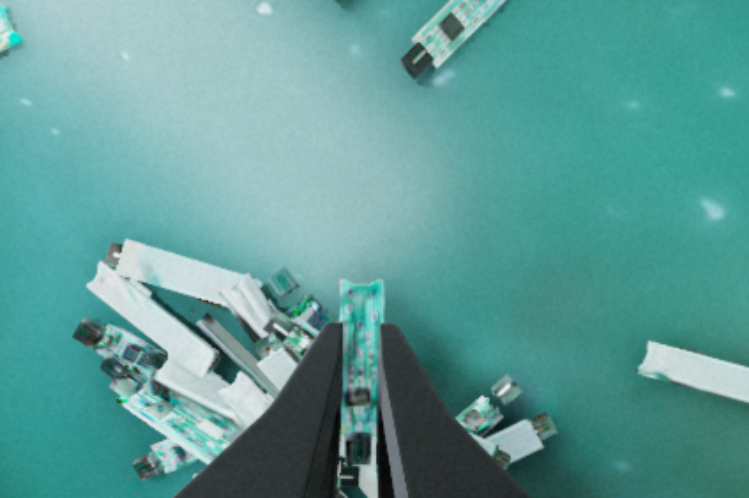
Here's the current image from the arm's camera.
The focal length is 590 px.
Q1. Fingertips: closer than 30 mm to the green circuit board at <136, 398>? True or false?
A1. False.

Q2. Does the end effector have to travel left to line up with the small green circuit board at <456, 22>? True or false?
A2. False.

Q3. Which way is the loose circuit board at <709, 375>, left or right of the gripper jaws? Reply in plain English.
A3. From the hand's current position, the loose circuit board at <709, 375> is to the right.

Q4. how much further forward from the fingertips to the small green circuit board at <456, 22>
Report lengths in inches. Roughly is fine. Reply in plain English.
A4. The along-axis distance from the fingertips to the small green circuit board at <456, 22> works out to 2 in.

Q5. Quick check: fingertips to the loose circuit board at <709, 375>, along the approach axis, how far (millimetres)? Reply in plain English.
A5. Along where the gripper points, the separation between its tips and the loose circuit board at <709, 375> is 21 mm.

